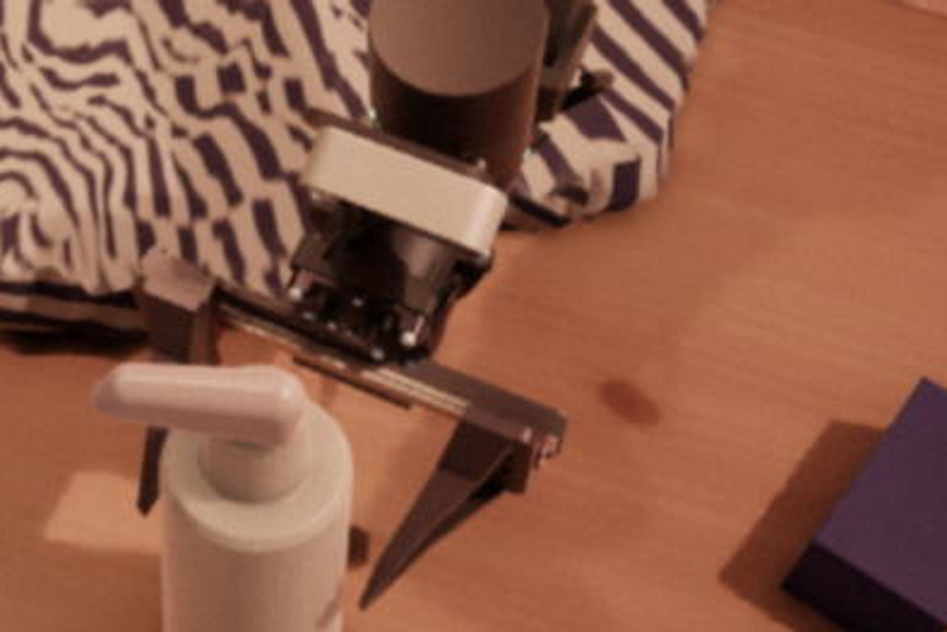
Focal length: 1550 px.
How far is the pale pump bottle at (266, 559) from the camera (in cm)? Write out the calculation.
Physical span ~ 6.5 cm
Edge pixels: (161, 559), (345, 559)
Apparent span = 345 - 161 = 184 px
Distance from the camera = focal length * physical span / apparent span = 1550 * 6.5 / 184 = 54.8 cm
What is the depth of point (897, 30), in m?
0.85
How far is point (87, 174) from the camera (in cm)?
73.3
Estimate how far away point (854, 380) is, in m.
0.72
